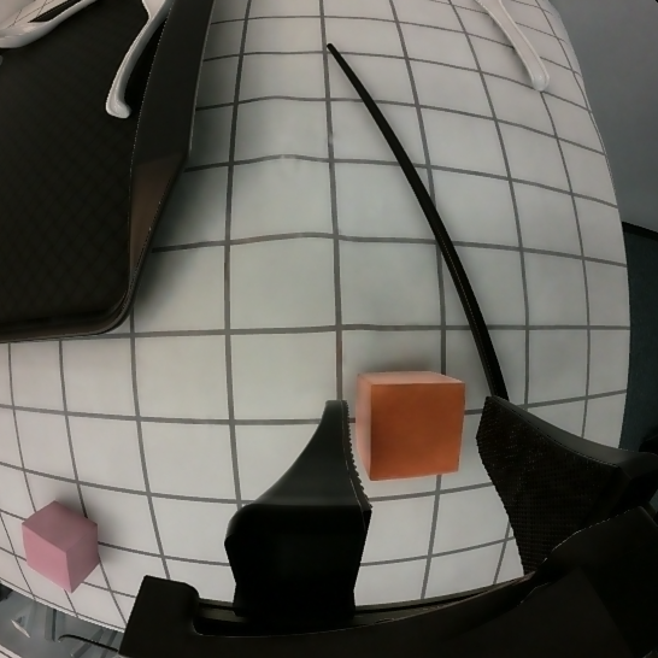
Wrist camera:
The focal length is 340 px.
**Question:** need to line the fingers up with the white spoon at pixel (152, 24), which way, left or right?
**Answer:** Going by the photo, left.

**Question:** Is the surface at (250, 450) to your left, gripper-wise?
**Answer:** Yes

**Question:** hmm, the surface at (424, 364)... left of my hand or right?
**Answer:** The surface at (424, 364)? right.

